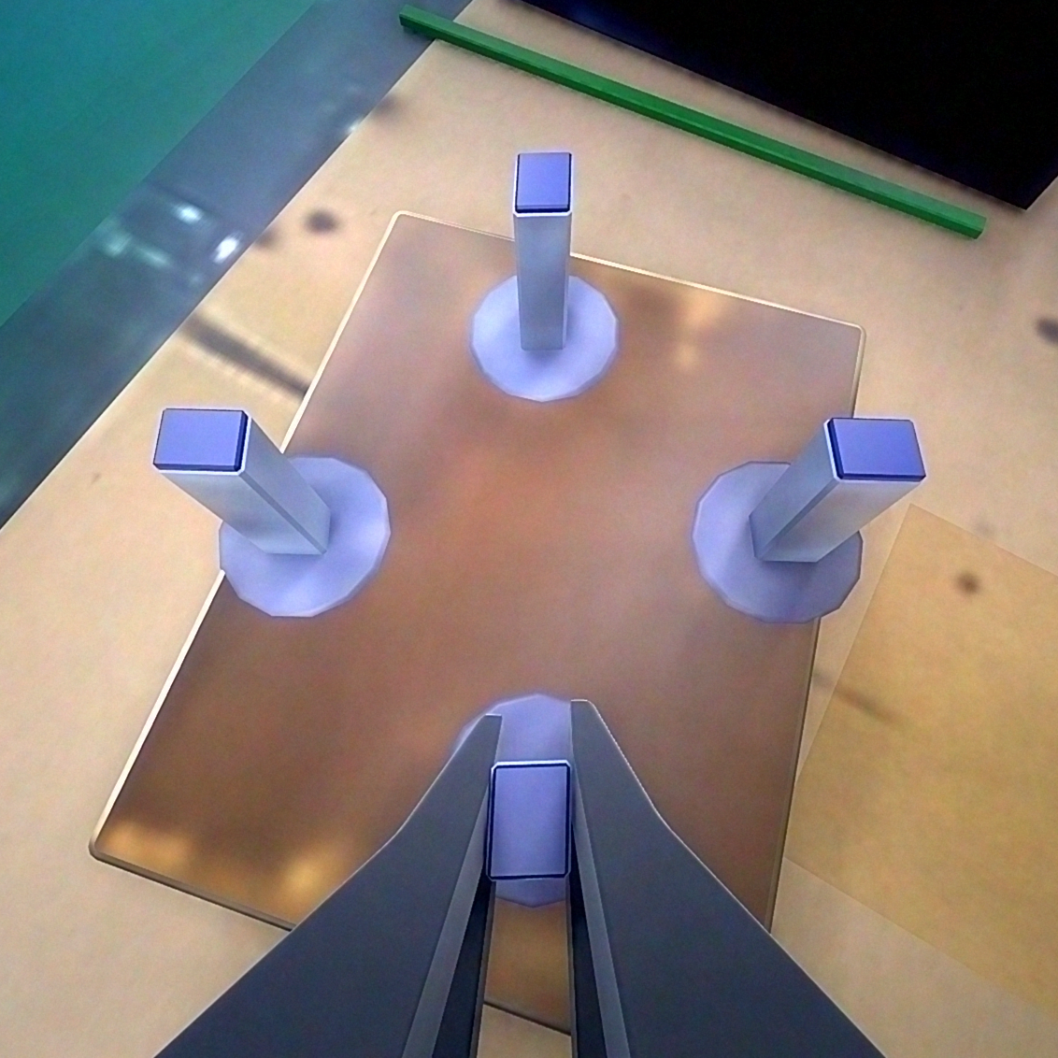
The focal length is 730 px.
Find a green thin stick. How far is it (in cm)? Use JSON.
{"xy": [831, 172], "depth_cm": 21.8}
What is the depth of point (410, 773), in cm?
12.7
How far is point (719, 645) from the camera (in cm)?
13.5
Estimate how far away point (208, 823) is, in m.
0.12
